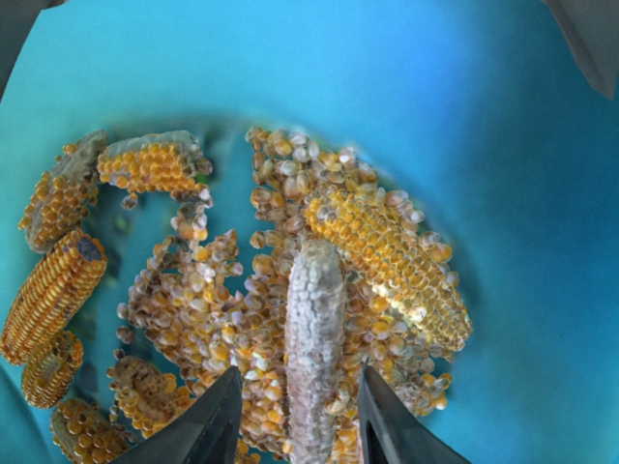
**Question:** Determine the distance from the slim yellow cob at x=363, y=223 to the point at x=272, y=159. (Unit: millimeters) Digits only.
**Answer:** 60

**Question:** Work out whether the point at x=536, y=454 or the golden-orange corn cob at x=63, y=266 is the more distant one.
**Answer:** golden-orange corn cob at x=63, y=266

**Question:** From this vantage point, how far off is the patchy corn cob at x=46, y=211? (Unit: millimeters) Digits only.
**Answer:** 107

